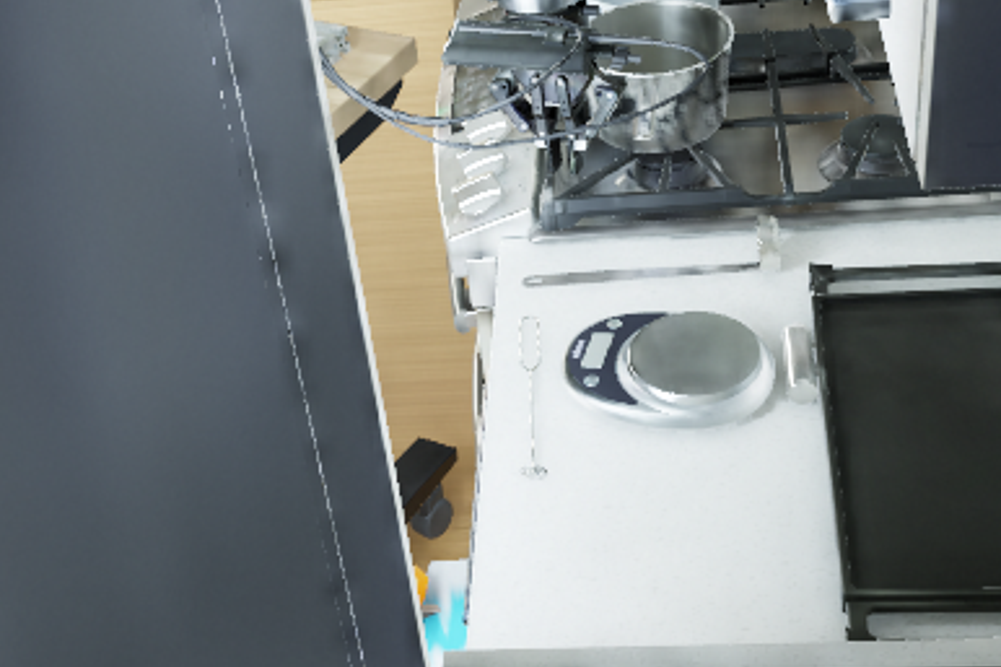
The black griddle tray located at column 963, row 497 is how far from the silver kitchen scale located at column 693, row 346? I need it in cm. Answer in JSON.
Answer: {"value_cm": 30}
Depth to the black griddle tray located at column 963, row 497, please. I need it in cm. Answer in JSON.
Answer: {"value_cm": 144}
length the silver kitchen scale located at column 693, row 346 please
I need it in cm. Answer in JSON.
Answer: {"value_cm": 20}
